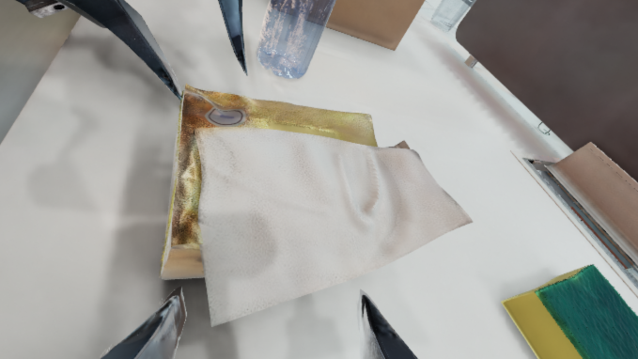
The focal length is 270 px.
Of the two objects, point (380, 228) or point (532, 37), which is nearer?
point (380, 228)

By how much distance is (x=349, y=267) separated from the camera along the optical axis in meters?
0.13

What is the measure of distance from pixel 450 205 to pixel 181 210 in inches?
5.14

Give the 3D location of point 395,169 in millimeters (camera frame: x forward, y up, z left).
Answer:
(159, 6, -43)

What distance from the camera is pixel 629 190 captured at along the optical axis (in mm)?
398

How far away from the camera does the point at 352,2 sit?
42.7cm

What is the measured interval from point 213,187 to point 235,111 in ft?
0.18

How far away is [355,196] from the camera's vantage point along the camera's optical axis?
0.467 ft

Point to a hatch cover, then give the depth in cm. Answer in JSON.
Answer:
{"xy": [579, 172], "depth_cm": 44.3}

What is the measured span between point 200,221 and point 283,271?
1.63 inches

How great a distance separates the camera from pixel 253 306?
0.370ft

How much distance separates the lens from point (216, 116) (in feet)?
0.48

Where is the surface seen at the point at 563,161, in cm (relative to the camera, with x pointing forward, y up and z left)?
(46.1, 3.0, -39.4)

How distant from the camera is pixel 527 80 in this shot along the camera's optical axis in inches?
21.39

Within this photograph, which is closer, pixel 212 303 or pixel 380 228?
pixel 212 303

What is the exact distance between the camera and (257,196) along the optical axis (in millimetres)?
121

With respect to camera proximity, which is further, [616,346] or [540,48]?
[540,48]

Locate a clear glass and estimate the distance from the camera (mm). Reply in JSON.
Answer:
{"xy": [461, 1], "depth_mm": 733}

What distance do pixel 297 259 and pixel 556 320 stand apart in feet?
0.64
